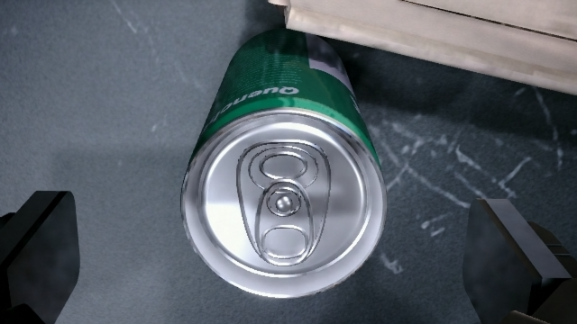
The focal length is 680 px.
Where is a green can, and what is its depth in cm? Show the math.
Pixel: (247, 200)
Endpoints: (201, 131), (387, 207)
Size in the image = √((387 − 201)² + (207 − 131)²) = 201 px
Real size ≈ 5.0 cm
Distance from the camera = focal length × real size / size in the image = 680 × 5.0 / 201 = 16.9 cm
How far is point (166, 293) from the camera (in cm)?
32.8
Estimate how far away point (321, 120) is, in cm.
16.1
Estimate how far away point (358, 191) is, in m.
0.171
